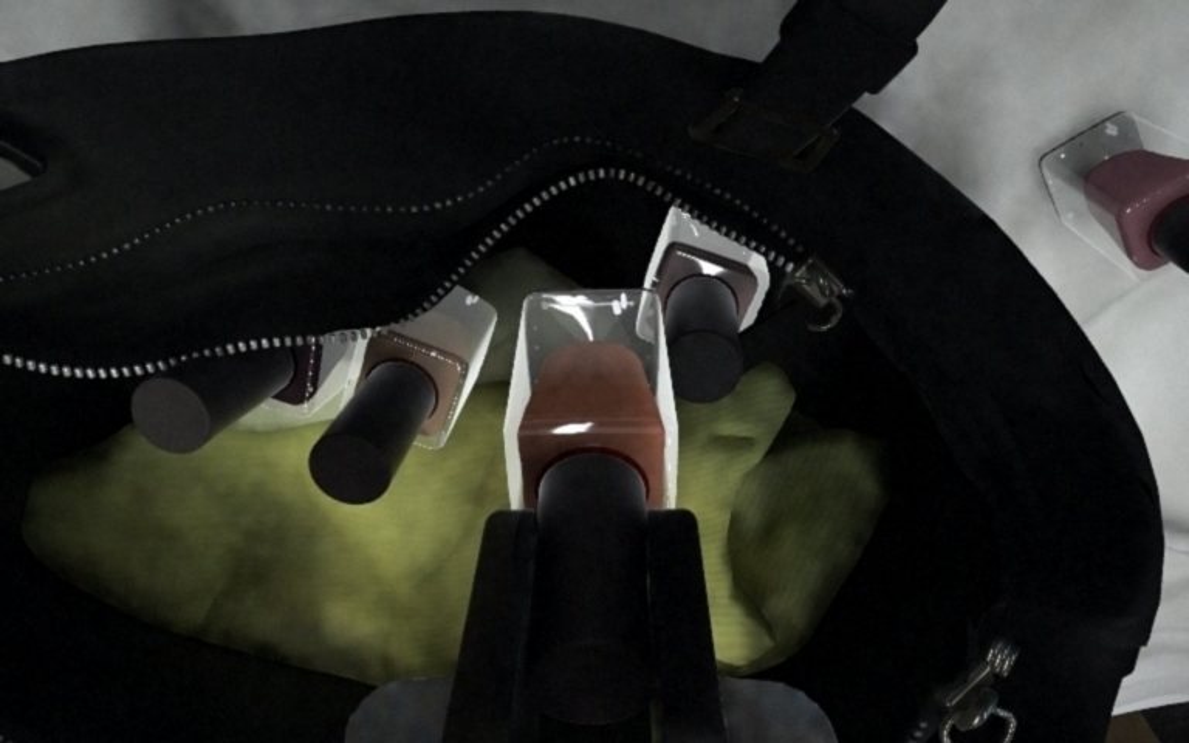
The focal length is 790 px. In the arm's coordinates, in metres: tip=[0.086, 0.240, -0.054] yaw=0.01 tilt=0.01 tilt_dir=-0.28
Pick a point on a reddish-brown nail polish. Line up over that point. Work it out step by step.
Reddish-brown nail polish: pixel (612, 403)
Spot straight below the gripper: (592, 520)
Error right in the image ≈ 0.003 m
Error up in the image ≈ 0.016 m
Image right, in the arm's axes = (cos(yaw), sin(yaw)) = (cos(0.01), sin(0.01)) = (1.000, 0.010)
Image up, in the arm's axes = (-sin(yaw), cos(yaw)) = (-0.010, 1.000)
Move = error right · image right + error up · image up = 0.003 · (1.000, 0.010) + 0.016 · (-0.010, 1.000) = (0.003, 0.016) m
Goal = tip + move = (0.086, 0.240) + (0.003, 0.016) = (0.089, 0.256) m
Distance to move = √(0.003² + 0.016²) = 0.016 m
Lined up before moving (within 0.02 m)? 0.016 < 0.02, so yes
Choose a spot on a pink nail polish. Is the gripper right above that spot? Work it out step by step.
Pink nail polish: pixel (1093, 166)
Spot straight below the gripper: (592, 520)
Error right in the image ≈ 0.142 m
Error up in the image ≈ 0.014 m
Image right, in the arm's axes = (cos(yaw), sin(yaw)) = (cos(0.01), sin(0.01)) = (1.000, 0.010)
Image up, in the arm's axes = (-sin(yaw), cos(yaw)) = (-0.010, 1.000)
Move = error right · image right + error up · image up = 0.142 · (1.000, 0.010) + 0.014 · (-0.010, 1.000) = (0.142, 0.015) m
Goal = tip + move = (0.086, 0.240) + (0.142, 0.015) = (0.228, 0.255) m
Distance to move = √(0.142² + 0.015²) = 0.143 m
Lined up (within 0.02 m)? 0.143 ≥ 0.02, so no
